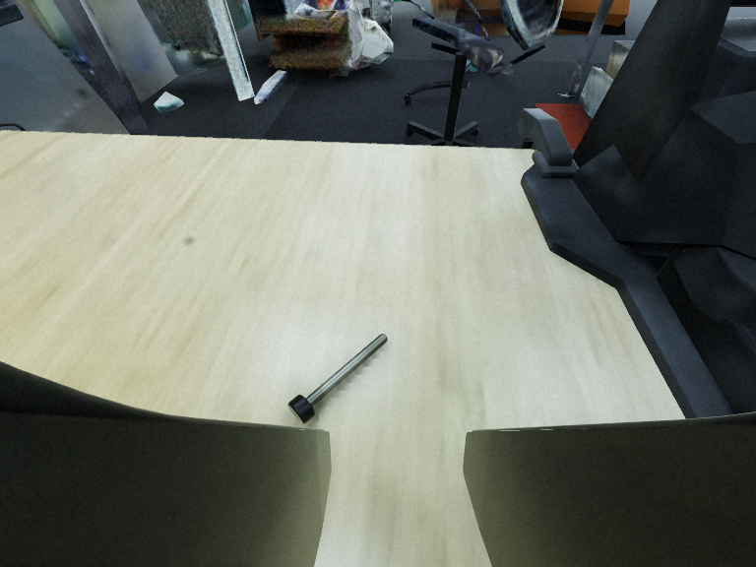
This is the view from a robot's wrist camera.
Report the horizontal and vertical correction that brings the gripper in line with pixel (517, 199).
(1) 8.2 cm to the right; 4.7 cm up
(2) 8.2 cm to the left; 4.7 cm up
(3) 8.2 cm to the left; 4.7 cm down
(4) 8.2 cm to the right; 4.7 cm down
1
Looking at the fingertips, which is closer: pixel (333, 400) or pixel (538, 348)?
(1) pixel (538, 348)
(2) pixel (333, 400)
2
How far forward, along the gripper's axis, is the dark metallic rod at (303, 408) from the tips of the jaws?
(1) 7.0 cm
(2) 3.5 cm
2
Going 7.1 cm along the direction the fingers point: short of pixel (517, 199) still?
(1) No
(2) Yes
2
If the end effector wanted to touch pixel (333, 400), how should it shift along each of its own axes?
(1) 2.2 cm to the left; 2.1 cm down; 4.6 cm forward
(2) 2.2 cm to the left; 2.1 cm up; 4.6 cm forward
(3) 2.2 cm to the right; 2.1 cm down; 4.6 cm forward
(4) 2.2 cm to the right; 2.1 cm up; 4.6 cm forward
1
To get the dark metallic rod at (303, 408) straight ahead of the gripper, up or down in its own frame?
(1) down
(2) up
1
